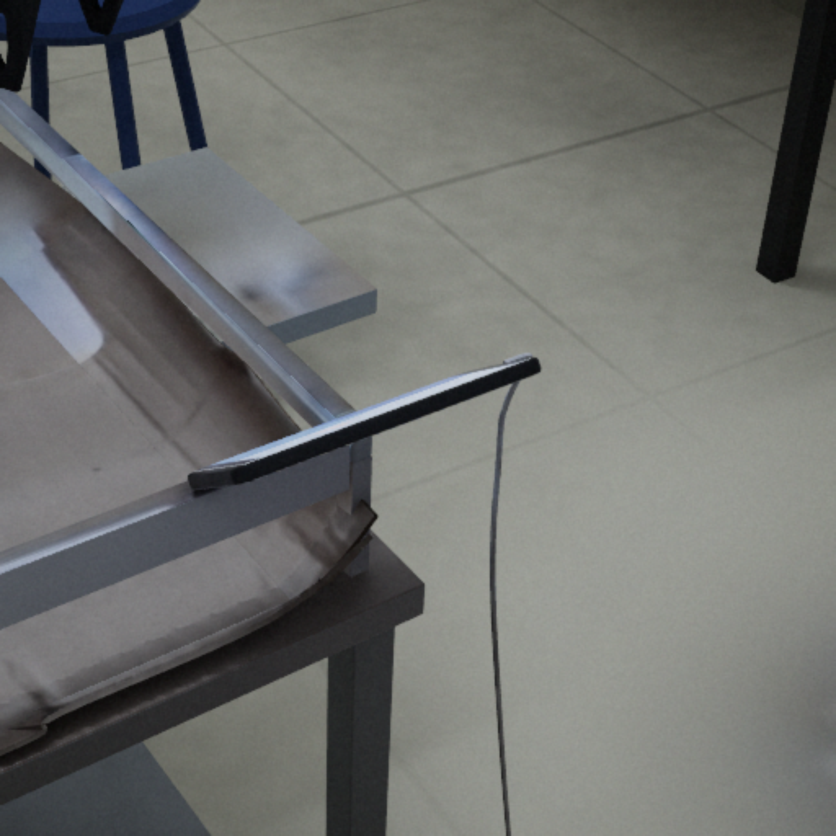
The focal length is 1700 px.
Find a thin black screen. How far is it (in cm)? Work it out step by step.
Pixel: (345, 426)
Edge pixels: (191, 487), (538, 360)
Apparent span = sqrt((538 - 191)^2 + (487 - 360)^2) = 370 px
Actual span ≈ 17.4 cm
Depth = focal length * actual span / apparent span = 1700 * 17.4 / 370 = 79.9 cm
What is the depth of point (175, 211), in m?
1.260
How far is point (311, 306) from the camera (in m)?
1.166
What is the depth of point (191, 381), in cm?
99.9
